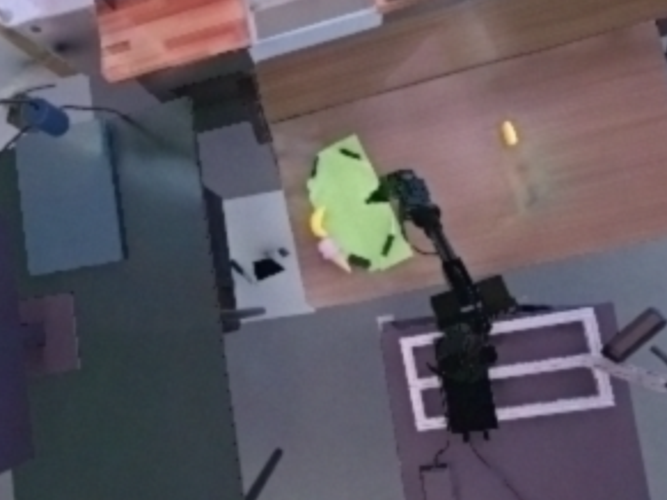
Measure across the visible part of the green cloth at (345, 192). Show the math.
Physical span ≈ 28.9 cm
Edges: (325, 149), (382, 270)
Apparent span = √((382 - 325)² + (270 - 149)²) = 134 px
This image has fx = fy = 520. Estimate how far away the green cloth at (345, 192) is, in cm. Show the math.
Distance = focal length · physical span / apparent span = 520 · 28.9 / 134 = 112.1 cm
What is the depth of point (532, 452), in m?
1.073
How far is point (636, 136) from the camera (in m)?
1.029
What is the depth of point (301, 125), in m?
1.154
